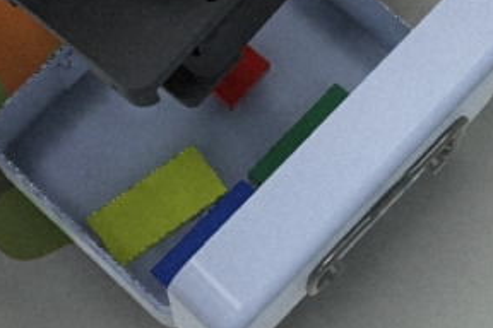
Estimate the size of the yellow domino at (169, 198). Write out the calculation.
True size ≈ 4.4 cm
Endpoints: (104, 244), (211, 169)
Size in the image = sqrt((211 - 104)^2 + (244 - 169)^2) = 131 px
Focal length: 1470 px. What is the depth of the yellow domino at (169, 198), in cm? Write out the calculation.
Distance = focal length * true size / size in the image = 1470 * 4.4 / 131 = 49.4 cm
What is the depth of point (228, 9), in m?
0.356
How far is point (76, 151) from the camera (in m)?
0.511
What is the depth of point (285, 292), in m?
0.388
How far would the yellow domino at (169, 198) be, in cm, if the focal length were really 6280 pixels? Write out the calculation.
Distance = focal length * true size / size in the image = 6280 * 4.4 / 131 = 210.9 cm
